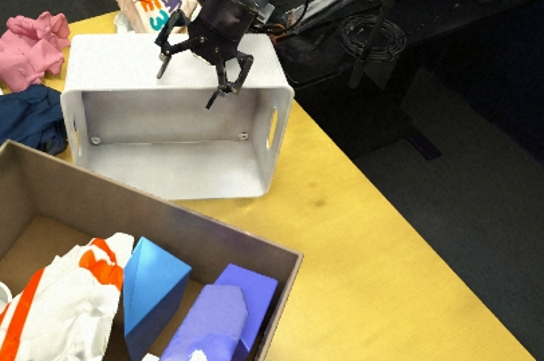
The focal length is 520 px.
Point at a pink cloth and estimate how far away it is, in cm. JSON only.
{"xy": [46, 40], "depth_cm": 120.7}
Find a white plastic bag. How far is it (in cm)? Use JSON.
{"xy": [62, 292], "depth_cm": 69.5}
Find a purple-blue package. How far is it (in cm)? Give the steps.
Pixel: (220, 306)
Opposite edges: (188, 312), (250, 351)
Span in the image = √((250 − 188)² + (351 − 312)²) = 73 px
Real span ≈ 9.0 cm
Distance from the camera = focal length × real span / span in the image = 520 × 9.0 / 73 = 64.1 cm
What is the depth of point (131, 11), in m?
1.248
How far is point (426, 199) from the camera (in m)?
2.069
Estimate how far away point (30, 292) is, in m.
0.712
